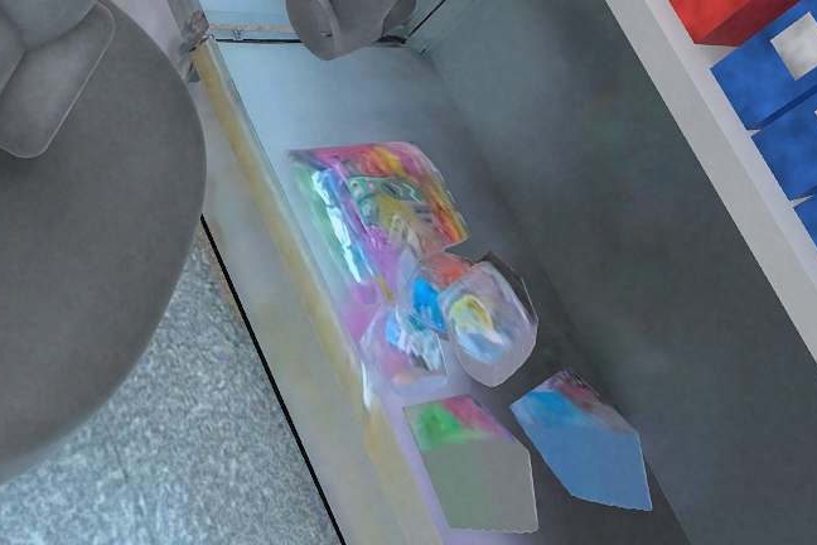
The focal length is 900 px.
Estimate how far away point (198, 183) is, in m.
0.918
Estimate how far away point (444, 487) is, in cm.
97.8
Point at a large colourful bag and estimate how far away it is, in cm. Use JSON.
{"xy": [358, 206], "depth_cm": 107.1}
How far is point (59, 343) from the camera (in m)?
0.733
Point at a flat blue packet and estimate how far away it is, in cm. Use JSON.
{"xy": [571, 449], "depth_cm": 111.1}
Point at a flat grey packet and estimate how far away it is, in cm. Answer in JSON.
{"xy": [473, 466], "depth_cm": 100.6}
